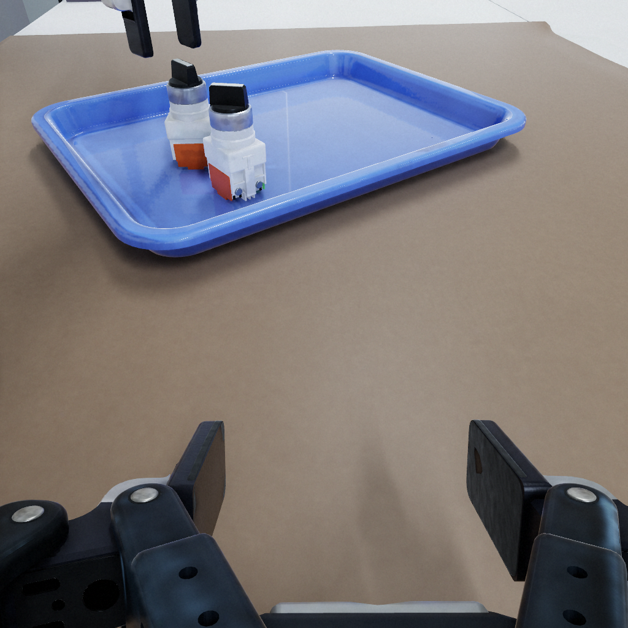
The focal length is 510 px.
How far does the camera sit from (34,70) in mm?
596

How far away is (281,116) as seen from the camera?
0.476 m

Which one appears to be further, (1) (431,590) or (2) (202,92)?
(2) (202,92)

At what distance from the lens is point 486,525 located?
4.89 inches

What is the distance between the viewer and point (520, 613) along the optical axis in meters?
0.062

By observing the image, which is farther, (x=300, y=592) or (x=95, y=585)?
(x=300, y=592)

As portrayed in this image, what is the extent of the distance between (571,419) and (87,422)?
20.6 cm

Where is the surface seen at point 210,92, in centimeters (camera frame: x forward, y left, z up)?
(31.8, 6.4, 13.8)

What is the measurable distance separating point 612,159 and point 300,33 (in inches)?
19.30

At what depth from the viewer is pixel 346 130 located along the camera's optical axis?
0.450 meters

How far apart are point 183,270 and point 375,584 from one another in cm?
19.8

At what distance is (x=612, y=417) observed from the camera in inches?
8.58

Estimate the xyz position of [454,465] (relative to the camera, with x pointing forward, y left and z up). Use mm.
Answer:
(201, -55, -59)

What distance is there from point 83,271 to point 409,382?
198 mm

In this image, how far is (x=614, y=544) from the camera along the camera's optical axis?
80 mm

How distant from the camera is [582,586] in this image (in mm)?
65

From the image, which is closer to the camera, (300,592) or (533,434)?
(300,592)
